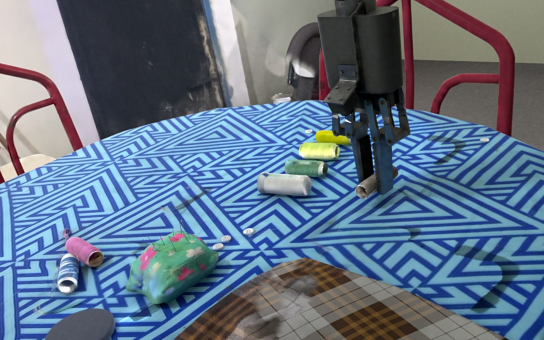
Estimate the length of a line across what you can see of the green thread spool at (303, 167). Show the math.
Actual size ≈ 5.9 cm
Endpoints: (284, 167), (327, 169)
Size in the image = √((327 − 284)² + (169 − 167)²) = 43 px
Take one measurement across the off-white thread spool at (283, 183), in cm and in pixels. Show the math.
Actual size ≈ 7.0 cm
Endpoints: (257, 182), (311, 186)
Size in the image = √((311 − 257)² + (186 − 182)²) = 54 px
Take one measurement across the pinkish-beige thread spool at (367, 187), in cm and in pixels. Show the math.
Actual size ≈ 2.6 cm
Endpoints: (357, 194), (376, 182)
Size in the image = √((376 − 357)² + (194 − 182)²) = 22 px
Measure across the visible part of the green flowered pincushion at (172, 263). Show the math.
Actual size ≈ 8.7 cm
Endpoints: (133, 292), (204, 242)
Size in the image = √((204 − 133)² + (292 − 242)²) = 87 px
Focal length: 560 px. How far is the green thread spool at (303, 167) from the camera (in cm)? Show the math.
Depth = focal length × actual size / size in the image = 560 × 5.9 / 43 = 76.8 cm
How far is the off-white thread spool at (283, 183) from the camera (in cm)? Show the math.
Depth = focal length × actual size / size in the image = 560 × 7.0 / 54 = 72.6 cm
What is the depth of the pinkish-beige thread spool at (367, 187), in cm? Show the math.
Depth = focal length × actual size / size in the image = 560 × 2.6 / 22 = 66.2 cm
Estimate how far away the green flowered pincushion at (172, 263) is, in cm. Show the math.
Depth = focal length × actual size / size in the image = 560 × 8.7 / 87 = 56.0 cm
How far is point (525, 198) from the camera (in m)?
0.616
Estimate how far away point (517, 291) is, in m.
0.480
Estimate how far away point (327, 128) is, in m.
0.926
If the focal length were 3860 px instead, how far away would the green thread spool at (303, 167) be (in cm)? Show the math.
Depth = focal length × actual size / size in the image = 3860 × 5.9 / 43 = 529.6 cm
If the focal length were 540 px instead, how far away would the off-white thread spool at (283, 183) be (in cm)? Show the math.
Depth = focal length × actual size / size in the image = 540 × 7.0 / 54 = 70.0 cm
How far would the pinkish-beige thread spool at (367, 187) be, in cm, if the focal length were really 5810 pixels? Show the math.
Depth = focal length × actual size / size in the image = 5810 × 2.6 / 22 = 686.6 cm
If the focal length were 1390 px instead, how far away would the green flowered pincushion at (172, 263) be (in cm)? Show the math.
Depth = focal length × actual size / size in the image = 1390 × 8.7 / 87 = 139.0 cm
